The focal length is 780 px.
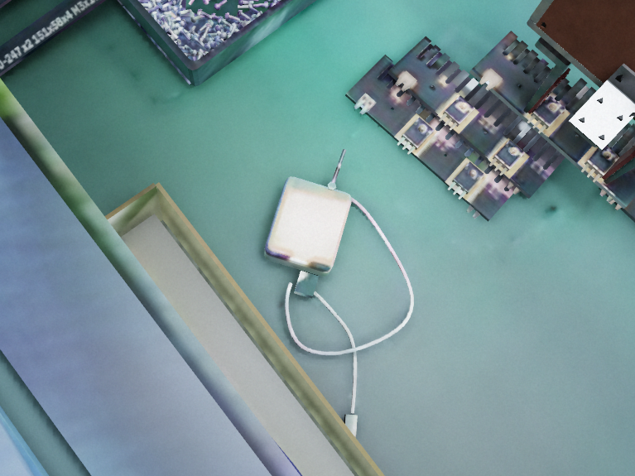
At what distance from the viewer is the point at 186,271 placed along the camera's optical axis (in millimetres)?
548

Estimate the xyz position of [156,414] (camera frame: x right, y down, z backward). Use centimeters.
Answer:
(-5.4, 6.0, -26.5)

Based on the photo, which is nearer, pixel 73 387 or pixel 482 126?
pixel 73 387

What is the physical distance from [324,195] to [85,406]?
0.345 meters

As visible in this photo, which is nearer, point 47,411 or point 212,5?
point 47,411

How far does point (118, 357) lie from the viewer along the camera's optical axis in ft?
0.881

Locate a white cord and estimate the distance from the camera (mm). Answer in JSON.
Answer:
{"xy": [358, 204], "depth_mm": 606}

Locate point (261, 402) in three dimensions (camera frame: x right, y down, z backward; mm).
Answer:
(-38, 112, -533)

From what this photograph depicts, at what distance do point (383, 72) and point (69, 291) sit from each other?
1.393 feet

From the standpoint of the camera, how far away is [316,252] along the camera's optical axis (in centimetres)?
57.5

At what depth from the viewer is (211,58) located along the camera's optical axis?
0.594m

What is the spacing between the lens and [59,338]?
26.7cm

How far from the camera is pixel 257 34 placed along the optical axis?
2.037 ft

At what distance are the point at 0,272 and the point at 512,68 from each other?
1.428 feet

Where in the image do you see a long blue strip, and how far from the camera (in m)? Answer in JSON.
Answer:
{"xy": [45, 262], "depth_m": 0.273}

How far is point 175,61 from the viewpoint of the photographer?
2.005ft

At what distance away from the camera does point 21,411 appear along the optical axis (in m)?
0.270

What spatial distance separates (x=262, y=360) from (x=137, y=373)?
27.5cm

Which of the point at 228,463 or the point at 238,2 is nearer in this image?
the point at 228,463
